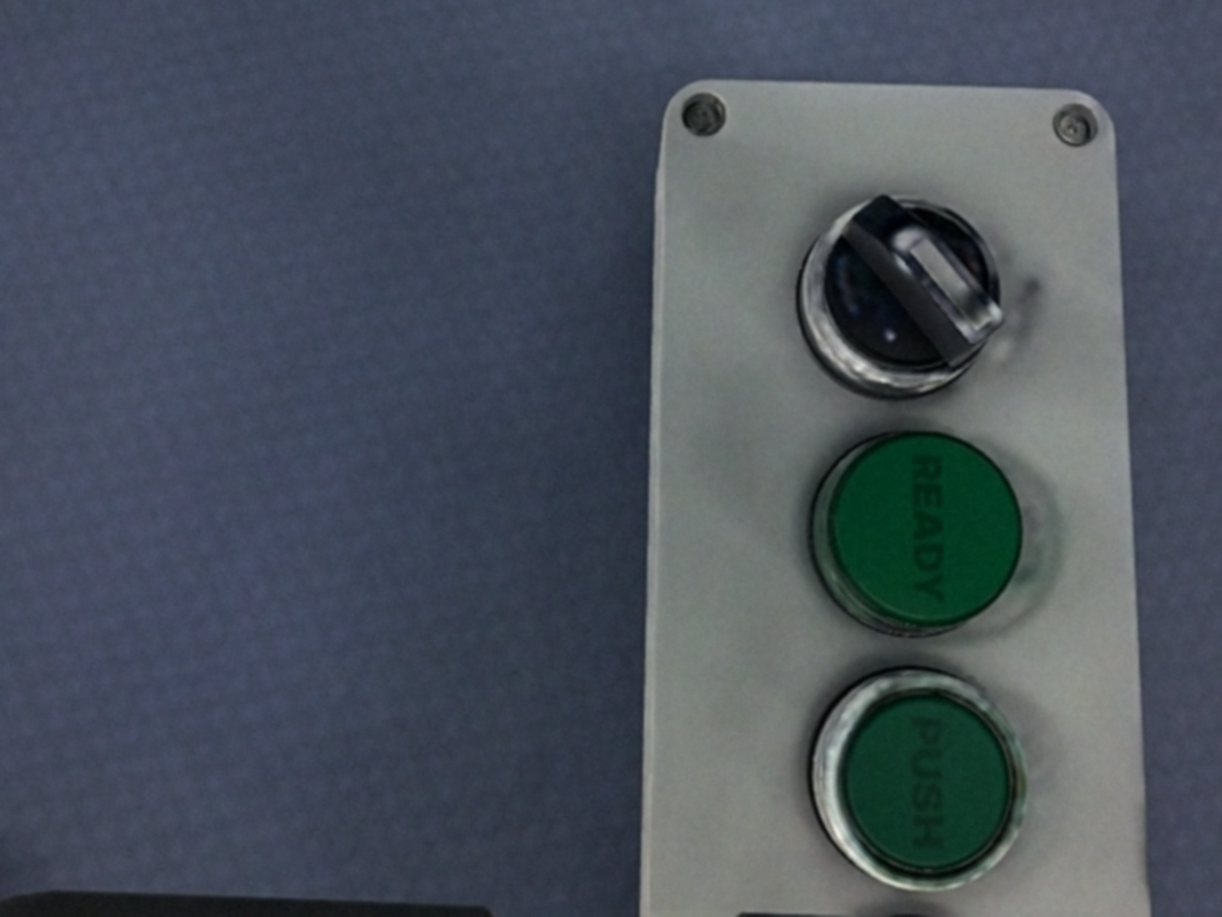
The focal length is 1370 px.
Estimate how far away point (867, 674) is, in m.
0.19
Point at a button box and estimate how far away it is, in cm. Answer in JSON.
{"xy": [800, 717], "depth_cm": 19.4}
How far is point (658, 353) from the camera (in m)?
0.21
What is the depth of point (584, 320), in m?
0.27
